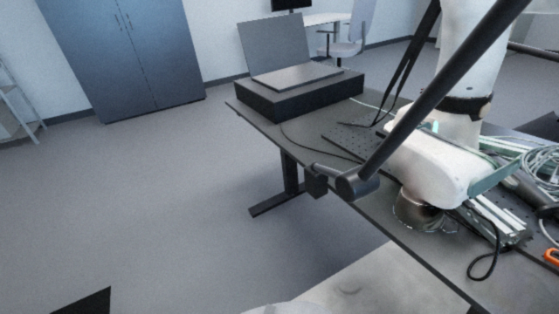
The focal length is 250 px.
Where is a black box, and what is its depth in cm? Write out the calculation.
Position in the image: (248, 92)
Opposite edges: (246, 104), (364, 74)
Span in the image = √((364 - 246)² + (104 - 74)²) = 122 px
Physical span ≈ 51.2 cm
Depth = focal length × physical span / span in the image = 250 × 51.2 / 122 = 104.9 cm
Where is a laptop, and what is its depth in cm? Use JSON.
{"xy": [270, 51], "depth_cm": 113.1}
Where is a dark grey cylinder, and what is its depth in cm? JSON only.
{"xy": [411, 205], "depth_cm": 47.8}
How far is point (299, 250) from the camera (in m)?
1.281
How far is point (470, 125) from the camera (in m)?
0.548
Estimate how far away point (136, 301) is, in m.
1.139
